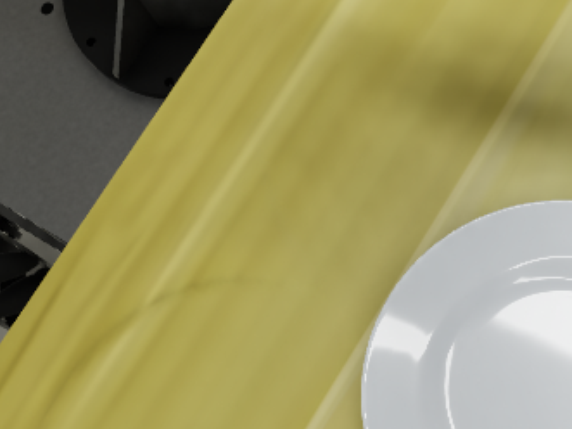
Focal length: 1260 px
Prompt: Camera distance of the point at <185, 33>?
Response: 1.062 metres

Prompt: Which of these is closer to the viewer: the point at <94, 166> or the point at <496, 407>?
Response: the point at <496, 407>

Prompt: depth from camera for the point at <488, 379>
Response: 0.467 metres

